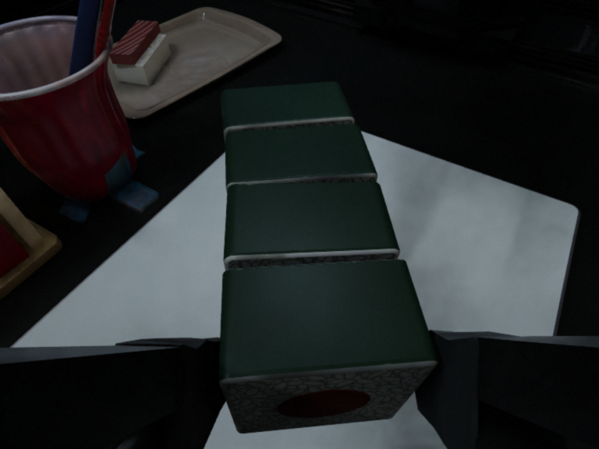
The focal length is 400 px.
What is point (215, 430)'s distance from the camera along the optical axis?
0.207m

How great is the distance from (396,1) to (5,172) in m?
0.455

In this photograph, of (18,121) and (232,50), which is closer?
(18,121)

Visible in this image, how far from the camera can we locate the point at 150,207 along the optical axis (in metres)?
0.315

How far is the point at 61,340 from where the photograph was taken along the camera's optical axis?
0.238 metres

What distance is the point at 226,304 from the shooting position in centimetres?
7.1

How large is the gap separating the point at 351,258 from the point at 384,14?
1.519ft

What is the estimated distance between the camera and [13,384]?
1.15 inches

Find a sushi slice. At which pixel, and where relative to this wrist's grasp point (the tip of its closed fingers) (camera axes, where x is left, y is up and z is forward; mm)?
[317, 333], offset (1, 10, -25)

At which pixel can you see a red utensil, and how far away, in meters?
(108, 5), 0.231 meters

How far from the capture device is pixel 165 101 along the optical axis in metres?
0.390

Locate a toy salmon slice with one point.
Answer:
[140, 32]

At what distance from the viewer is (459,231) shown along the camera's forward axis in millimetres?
293

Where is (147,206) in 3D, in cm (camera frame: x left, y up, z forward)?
(12.1, 1.5, 31.5)

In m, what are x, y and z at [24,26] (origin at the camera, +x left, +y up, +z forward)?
(0.193, 0.139, 0.278)

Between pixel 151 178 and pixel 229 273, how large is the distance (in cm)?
28.9

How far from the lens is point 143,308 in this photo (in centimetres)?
25.2

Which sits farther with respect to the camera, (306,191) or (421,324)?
(306,191)

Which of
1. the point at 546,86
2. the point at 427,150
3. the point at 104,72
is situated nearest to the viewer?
the point at 104,72

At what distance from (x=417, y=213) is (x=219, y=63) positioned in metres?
0.294
